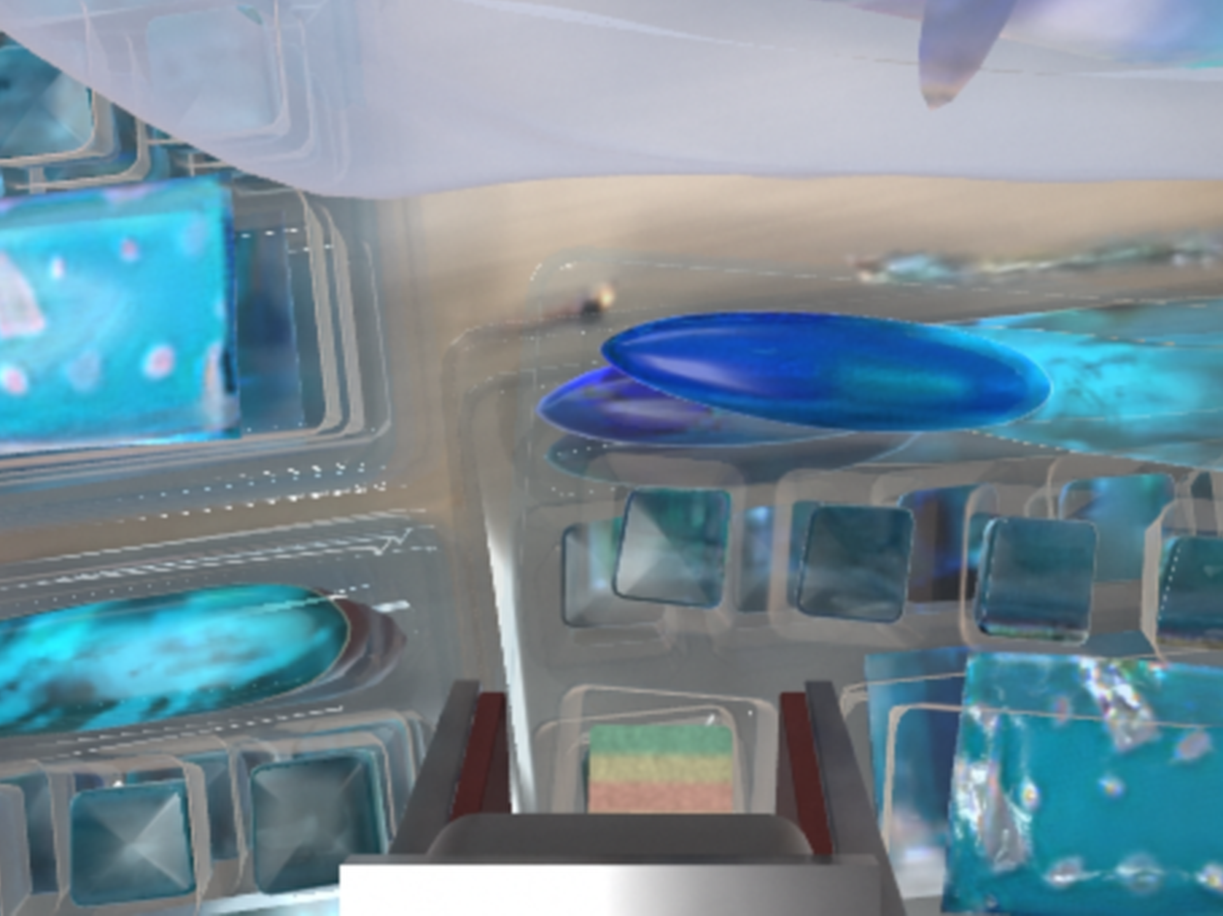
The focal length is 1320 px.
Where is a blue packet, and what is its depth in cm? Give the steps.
Position in the image: (60, 356)
Edge pixels: (10, 229), (27, 452)
Size in pixels = sqrt((27 - 10)^2 + (452 - 229)^2) = 224 px
Real size: about 3.5 cm
Depth = focal length * real size / size in pixels = 1320 * 3.5 / 224 = 20.6 cm
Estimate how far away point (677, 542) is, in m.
0.20
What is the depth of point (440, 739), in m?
0.15
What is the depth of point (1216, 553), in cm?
19.5
